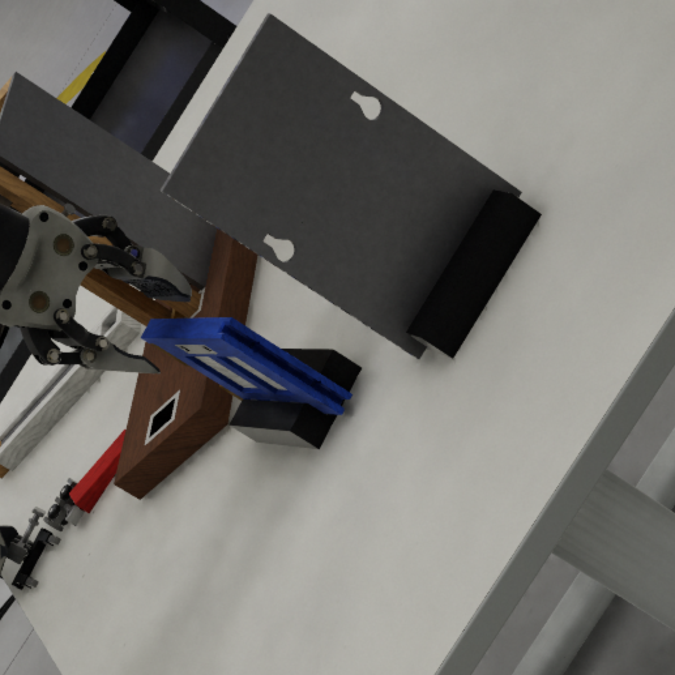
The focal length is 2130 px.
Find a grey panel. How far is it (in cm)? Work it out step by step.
Pixel: (260, 158)
Endpoints: (214, 101), (451, 257)
Apparent size = √((451 - 214)² + (257 - 101)²) = 284 px
Physical size ≈ 17.5 cm
Distance from the camera = focal length × physical size / apparent size = 2130 × 17.5 / 284 = 131.2 cm
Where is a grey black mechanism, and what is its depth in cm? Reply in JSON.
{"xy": [55, 517], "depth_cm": 168.7}
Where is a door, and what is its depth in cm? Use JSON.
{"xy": [229, 354], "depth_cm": 133.7}
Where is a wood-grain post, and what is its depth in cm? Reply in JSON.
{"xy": [48, 393], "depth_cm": 183.6}
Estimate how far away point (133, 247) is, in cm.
136.2
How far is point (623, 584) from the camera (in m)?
1.23
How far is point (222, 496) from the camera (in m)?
1.45
